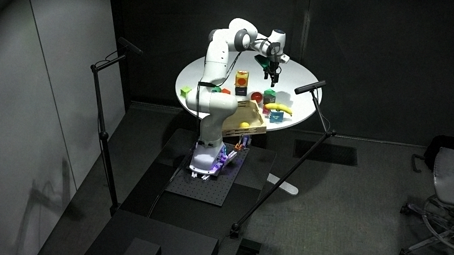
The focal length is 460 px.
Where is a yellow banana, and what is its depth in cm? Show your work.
Location: (285, 109)
Edges: (267, 104), (291, 111)
Apparent size = √((291 − 267)² + (111 − 104)²) = 25 px
Actual size ≈ 15.7 cm
Depth = focal length × actual size / apparent size = 460 × 15.7 / 25 = 288.9 cm
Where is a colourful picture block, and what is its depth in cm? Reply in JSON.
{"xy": [244, 79], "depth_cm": 293.8}
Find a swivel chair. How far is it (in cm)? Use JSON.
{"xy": [441, 164], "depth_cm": 276.0}
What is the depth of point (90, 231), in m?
3.017
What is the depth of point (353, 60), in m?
3.447
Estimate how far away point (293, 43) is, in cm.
347.1
